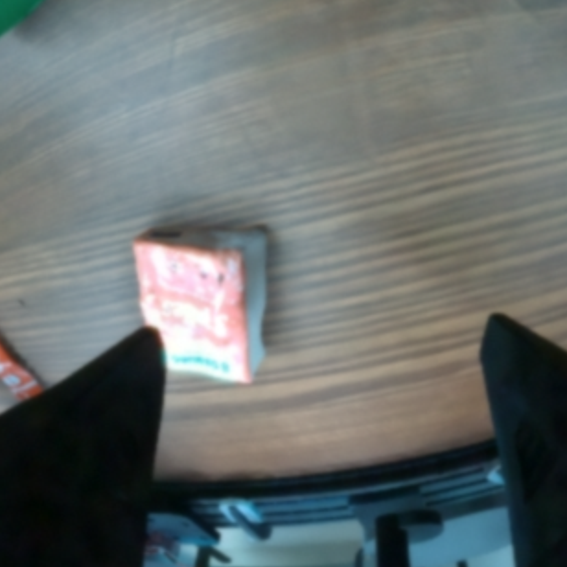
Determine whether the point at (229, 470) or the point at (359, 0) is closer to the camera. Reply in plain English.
Of the point at (229, 470) and the point at (359, 0), the lower depth value goes to the point at (359, 0).
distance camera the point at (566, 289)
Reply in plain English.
Along the camera's viewing axis, the point at (566, 289) is 7.6 inches out.
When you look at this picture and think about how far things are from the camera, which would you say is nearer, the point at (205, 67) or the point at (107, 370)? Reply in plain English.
Looking at the point at (205, 67) and the point at (107, 370), the camera sits closer to the point at (107, 370).
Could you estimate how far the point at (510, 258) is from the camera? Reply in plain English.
Along the camera's viewing axis, the point at (510, 258) is 7.3 inches out.
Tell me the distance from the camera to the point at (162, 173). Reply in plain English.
From the viewpoint of this photo, the point at (162, 173) is 6.9 inches away.
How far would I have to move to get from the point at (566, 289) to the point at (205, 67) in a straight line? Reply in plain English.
The point at (566, 289) and the point at (205, 67) are 8.2 inches apart.
